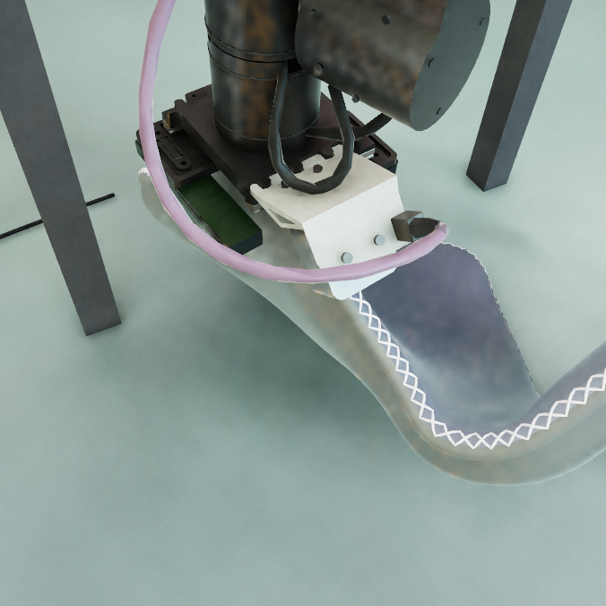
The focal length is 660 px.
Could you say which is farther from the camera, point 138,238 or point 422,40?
point 138,238

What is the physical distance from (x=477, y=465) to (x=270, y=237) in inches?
7.49

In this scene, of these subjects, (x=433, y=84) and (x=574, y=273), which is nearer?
(x=433, y=84)

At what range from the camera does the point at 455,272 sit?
778mm

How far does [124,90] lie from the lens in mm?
1054

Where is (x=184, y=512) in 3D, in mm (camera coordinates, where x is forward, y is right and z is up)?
(634, -114, -201)

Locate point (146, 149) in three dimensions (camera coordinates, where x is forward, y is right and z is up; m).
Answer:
(0.247, -0.059, 0.058)

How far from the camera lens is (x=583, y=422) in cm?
35.9

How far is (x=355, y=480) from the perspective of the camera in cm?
65.9

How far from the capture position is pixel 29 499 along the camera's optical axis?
0.636m

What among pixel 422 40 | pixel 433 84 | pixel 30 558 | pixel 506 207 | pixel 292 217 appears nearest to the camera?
pixel 422 40

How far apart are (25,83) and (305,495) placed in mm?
443

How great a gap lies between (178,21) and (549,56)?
2.288 ft

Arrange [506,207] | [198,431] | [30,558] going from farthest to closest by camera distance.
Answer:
[506,207]
[198,431]
[30,558]

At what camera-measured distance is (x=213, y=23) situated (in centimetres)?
29.5

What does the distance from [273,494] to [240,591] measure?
0.307 feet

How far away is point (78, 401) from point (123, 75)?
61.2 centimetres

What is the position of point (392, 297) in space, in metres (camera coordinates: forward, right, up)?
(0.711, 0.097, 0.006)

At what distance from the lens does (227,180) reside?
44.0cm

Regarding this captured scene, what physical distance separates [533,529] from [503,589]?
0.223 feet

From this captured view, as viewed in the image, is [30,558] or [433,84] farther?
[30,558]

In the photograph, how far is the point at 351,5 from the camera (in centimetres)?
24.8

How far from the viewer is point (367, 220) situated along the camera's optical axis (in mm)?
317
